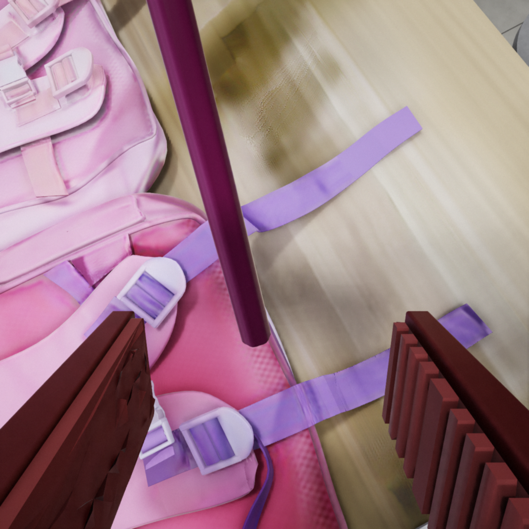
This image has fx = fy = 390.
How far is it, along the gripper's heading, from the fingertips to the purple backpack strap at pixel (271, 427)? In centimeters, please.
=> 13 centimeters
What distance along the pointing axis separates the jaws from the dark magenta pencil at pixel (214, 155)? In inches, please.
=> 1 inch
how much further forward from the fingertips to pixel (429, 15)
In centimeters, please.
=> 34 centimeters
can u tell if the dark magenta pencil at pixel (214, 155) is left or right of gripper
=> left
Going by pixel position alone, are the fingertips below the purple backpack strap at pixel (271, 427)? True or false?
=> false
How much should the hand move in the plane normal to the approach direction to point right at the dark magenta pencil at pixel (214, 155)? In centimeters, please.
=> left by 1 centimeter, up by 4 centimeters
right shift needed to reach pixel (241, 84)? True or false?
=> false
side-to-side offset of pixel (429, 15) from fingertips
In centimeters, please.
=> right by 15 centimeters
